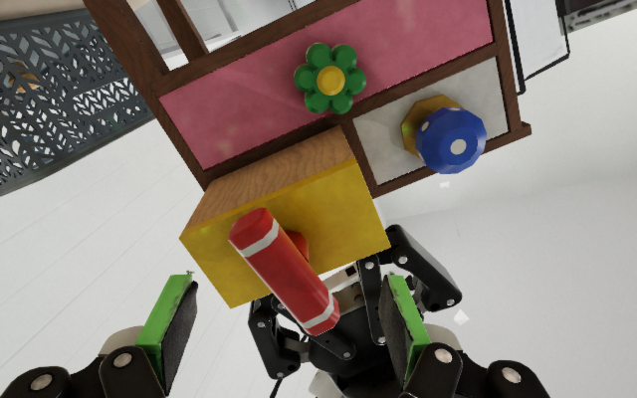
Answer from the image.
How far away from the viewer does the blue knob near (446, 153) sit in cm? Tell me briefly. Close to 19.6 cm.
How far away from the viewer does the grey plastic basket near (42, 56) sit in cm? Tell me briefly. Close to 32.8 cm.
How far away from the viewer does the spot at (236, 157) sit in cm? Tell me briefly. Close to 23.0 cm.
How far away from the viewer does the chest near (130, 54) sit in cm? Tell me briefly. Close to 19.8 cm.
How far away from the viewer does the green knob near (325, 87) sit in cm? Tell me briefly. Close to 18.1 cm.
How far away from the viewer does the drawer near (389, 150) sit in cm? Tell me briefly. Close to 23.5 cm.
